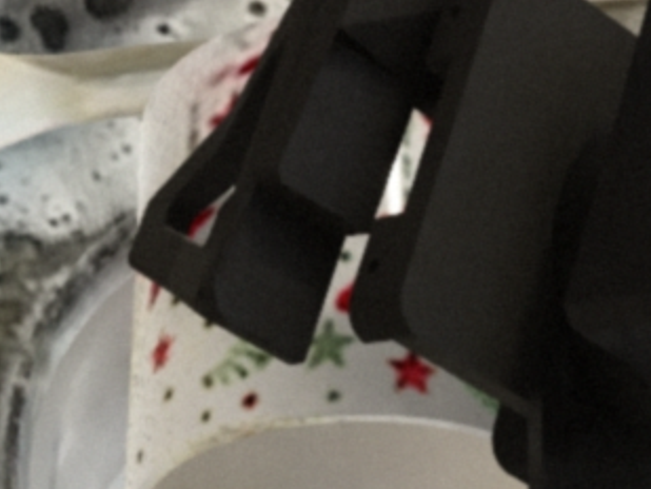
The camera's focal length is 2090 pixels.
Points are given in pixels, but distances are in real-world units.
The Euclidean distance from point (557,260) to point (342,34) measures forty-nine millimetres.
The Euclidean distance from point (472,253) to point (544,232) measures fifteen millimetres.
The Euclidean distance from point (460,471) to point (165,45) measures one hundred forty-seven millimetres.
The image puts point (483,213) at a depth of three hundred fifteen millimetres.
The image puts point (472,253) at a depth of three hundred twelve millimetres.
